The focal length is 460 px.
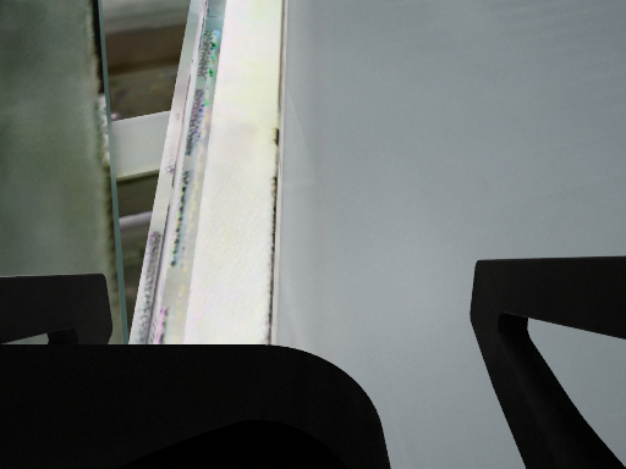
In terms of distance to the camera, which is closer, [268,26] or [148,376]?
[148,376]

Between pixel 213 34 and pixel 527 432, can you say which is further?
pixel 213 34

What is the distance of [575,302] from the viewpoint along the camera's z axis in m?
0.064

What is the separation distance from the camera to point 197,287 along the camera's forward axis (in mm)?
130

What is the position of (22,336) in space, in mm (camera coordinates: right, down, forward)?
(-46, 16, 73)

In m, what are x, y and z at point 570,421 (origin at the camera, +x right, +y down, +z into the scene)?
(0.041, 0.030, 0.074)

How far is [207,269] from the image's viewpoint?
133 millimetres

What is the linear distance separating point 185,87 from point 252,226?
65 millimetres

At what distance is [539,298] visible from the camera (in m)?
0.073

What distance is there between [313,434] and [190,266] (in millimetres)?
134

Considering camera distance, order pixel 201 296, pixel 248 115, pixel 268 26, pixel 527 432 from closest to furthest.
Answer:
1. pixel 527 432
2. pixel 201 296
3. pixel 248 115
4. pixel 268 26

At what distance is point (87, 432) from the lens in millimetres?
17

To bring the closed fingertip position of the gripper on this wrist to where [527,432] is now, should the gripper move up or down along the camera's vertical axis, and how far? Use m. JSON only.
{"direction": "down", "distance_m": 0.020}

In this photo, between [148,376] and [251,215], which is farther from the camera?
[251,215]

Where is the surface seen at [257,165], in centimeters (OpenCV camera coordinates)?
(-1.8, -2.2, 15.0)

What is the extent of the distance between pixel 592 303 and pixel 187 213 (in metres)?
0.123

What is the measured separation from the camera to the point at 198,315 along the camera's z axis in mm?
126

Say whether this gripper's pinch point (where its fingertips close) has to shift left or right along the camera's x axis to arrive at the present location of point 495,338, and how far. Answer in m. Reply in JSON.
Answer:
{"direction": "right", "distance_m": 0.040}

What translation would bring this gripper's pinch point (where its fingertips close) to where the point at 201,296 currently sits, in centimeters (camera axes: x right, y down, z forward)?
(-2.6, 0.4, 2.7)

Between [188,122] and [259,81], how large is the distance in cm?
3.0

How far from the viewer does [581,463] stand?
69 millimetres

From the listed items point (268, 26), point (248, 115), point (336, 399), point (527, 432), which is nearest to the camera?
point (336, 399)

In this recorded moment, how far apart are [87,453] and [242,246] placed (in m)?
0.121

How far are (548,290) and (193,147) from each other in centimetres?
13.0

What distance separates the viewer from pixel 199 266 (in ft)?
0.436

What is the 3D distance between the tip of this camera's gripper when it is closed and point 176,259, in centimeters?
5.8

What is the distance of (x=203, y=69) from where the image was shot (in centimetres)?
18.4
